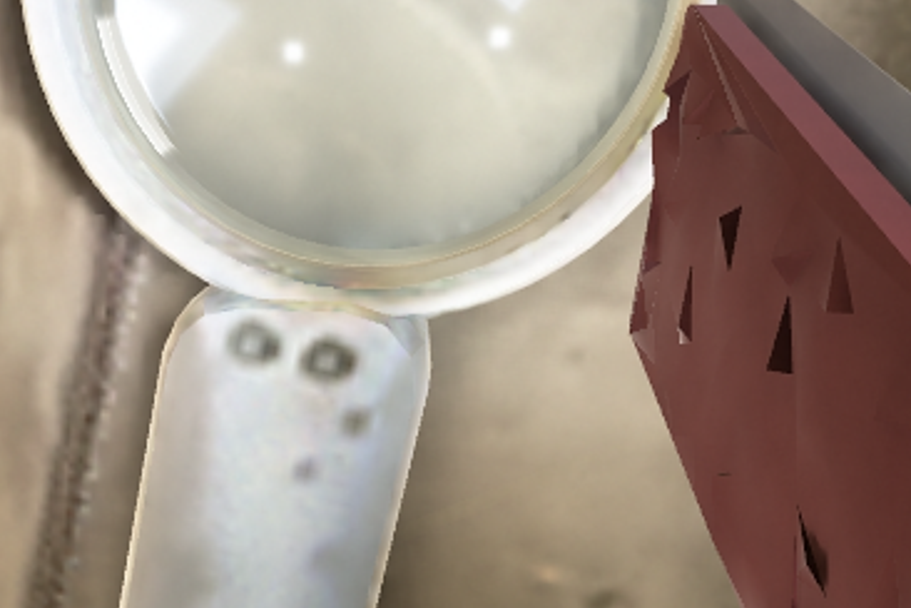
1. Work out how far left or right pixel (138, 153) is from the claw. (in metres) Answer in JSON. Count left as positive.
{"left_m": 0.017}
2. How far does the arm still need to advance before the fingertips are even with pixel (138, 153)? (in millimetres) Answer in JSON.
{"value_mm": 61}
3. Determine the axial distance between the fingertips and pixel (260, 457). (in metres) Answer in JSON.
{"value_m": 0.043}
